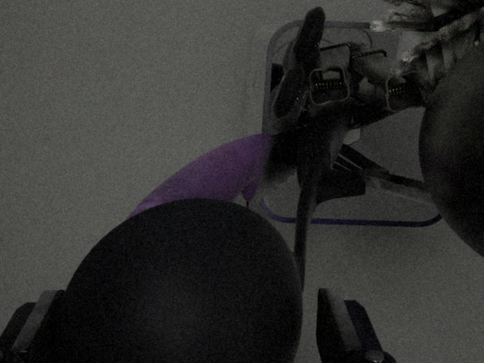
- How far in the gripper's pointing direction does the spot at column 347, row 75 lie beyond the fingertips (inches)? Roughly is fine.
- 3 inches
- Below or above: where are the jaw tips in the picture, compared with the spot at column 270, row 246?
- Below
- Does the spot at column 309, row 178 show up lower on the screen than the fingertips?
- No
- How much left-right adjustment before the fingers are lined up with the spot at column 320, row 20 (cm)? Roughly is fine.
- Right by 5 centimetres
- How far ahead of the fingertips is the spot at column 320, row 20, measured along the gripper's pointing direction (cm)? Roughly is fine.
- 6 centimetres
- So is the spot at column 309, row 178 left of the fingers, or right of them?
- Right
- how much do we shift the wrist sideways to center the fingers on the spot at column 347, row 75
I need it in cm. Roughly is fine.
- Right by 7 centimetres
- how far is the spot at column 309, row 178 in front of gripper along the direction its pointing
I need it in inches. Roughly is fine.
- 3 inches
